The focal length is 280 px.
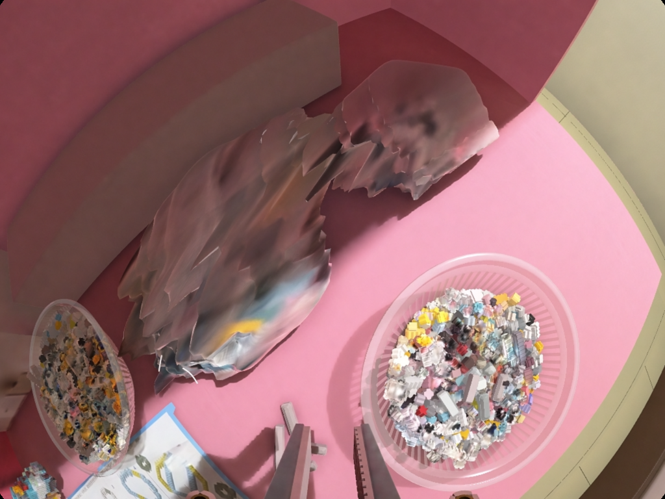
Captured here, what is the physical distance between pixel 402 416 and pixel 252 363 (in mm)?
99

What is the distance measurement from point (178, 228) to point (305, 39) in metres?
0.18

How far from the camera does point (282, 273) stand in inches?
6.52

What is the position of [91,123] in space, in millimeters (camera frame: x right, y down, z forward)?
(-226, -118, 180)

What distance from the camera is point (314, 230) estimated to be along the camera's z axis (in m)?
0.18

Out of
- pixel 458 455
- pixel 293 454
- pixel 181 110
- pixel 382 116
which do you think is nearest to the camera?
pixel 293 454

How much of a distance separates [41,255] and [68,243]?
2.9 cm

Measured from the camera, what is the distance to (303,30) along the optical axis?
182 millimetres

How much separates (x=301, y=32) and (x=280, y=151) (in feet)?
0.34

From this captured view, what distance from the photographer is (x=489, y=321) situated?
17.1 centimetres

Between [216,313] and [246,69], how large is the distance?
17.3 cm

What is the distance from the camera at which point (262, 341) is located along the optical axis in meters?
0.16

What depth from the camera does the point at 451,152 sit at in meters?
0.19

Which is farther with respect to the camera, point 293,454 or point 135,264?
point 135,264

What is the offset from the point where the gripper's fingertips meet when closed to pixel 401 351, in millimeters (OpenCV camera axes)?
(45, -26, 60)

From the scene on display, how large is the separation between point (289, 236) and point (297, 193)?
30 mm

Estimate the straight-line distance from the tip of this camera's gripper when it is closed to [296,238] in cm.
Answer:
11.6

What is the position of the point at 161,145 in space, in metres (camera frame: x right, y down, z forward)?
(-0.131, -0.079, 0.180)

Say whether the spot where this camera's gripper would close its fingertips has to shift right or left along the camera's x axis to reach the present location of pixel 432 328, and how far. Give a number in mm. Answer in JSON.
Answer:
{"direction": "right", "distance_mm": 70}

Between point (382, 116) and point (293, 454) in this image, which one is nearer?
point (293, 454)

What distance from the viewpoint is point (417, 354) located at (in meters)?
0.17

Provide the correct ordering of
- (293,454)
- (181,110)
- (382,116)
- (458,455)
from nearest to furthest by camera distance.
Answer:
1. (293,454)
2. (458,455)
3. (181,110)
4. (382,116)

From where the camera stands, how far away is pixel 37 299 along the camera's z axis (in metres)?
0.17

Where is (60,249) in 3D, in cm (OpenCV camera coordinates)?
(-23.3, 0.0, 16.4)

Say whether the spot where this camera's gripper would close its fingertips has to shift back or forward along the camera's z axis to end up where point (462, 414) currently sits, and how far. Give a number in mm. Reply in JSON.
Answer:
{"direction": "forward", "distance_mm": 43}

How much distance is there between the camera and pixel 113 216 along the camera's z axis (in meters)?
0.19

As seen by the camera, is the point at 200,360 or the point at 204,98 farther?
the point at 204,98
